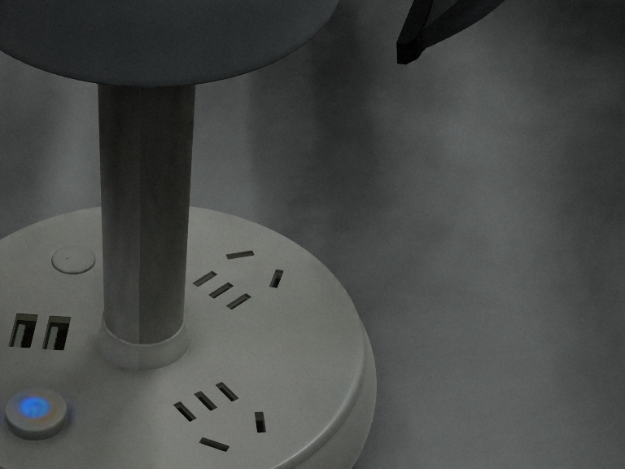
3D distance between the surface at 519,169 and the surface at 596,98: 4.7 centimeters
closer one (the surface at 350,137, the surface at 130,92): the surface at 130,92
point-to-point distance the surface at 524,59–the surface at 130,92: 24.6 centimeters
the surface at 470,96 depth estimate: 71.9 centimeters
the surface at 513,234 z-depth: 66.6 centimeters
